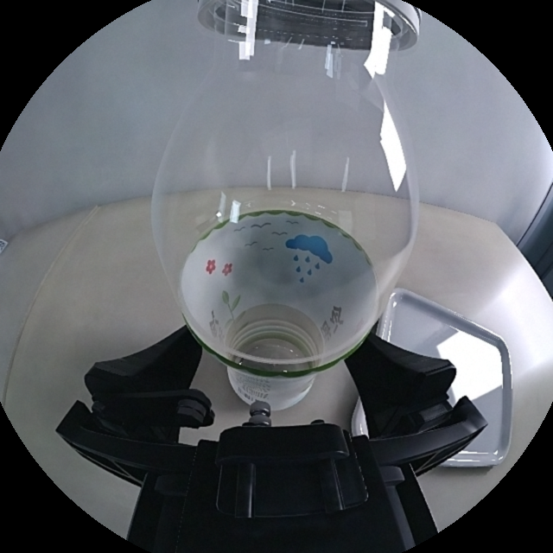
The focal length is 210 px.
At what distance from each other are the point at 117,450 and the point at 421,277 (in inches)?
14.03

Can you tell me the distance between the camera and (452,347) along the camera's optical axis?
0.186m

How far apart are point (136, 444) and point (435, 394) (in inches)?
3.95

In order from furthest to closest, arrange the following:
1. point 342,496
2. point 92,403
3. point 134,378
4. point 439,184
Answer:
point 439,184 → point 92,403 → point 134,378 → point 342,496

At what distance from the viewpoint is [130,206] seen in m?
0.363

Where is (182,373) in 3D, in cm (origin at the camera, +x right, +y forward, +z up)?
(-4.7, 9.0, -4.9)

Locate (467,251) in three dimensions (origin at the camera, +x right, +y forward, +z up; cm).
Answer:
(43.2, 33.2, 5.6)

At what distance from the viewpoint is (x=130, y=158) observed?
0.314 meters

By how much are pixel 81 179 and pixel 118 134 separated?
0.536 feet

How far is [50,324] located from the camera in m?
0.168

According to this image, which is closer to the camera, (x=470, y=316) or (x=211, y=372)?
(x=211, y=372)

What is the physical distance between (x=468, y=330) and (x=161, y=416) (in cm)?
34.2

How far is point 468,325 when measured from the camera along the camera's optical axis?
0.653ft

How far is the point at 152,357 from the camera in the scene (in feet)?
0.232

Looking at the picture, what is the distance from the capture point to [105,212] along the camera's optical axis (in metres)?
0.349

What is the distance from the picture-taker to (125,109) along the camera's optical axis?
23.2 cm

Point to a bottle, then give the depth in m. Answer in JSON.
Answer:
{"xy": [297, 179], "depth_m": 0.020}

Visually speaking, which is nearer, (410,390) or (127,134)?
(410,390)
